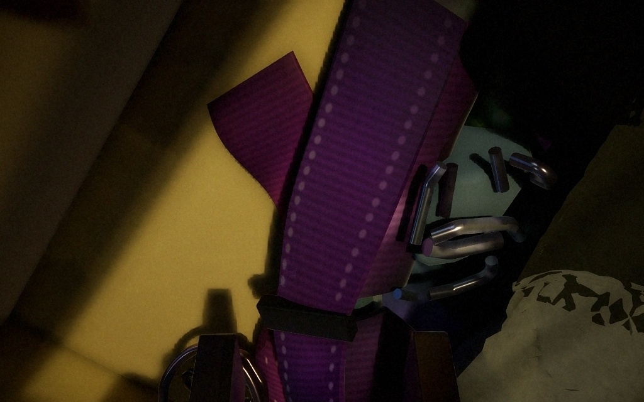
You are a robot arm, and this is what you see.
Operator: Does the camera see the spot at pixel (449, 56) at a greater distance than the spot at pixel (105, 16)?
a: Yes
b: No
Robot: a: Yes
Operator: is the spot at pixel (236, 208) behind the spot at pixel (482, 169) depth-wise
a: Yes
b: No
Robot: a: Yes
Operator: From this vantage point, how far off is the spot at pixel (217, 263)?
a: 32.8 centimetres
b: 18.2 centimetres
Robot: b: 18.2 centimetres
Operator: Is the spot at pixel (615, 337) at less than 20 centimetres from the camera?
a: Yes
b: No
Robot: a: Yes
Operator: What depth does the camera see the spot at pixel (61, 205) at?
a: 15.8 centimetres
b: 8.8 centimetres
Robot: a: 15.8 centimetres
Operator: how far away is the spot at pixel (61, 205) from the spot at pixel (482, 169)
a: 20.8 centimetres
b: 10.7 centimetres
Robot: b: 10.7 centimetres
Operator: need distance the spot at pixel (217, 263) to the spot at pixel (615, 337)
a: 11.1 centimetres
b: 20.2 centimetres
c: 37.1 centimetres
Robot: a: 11.1 centimetres
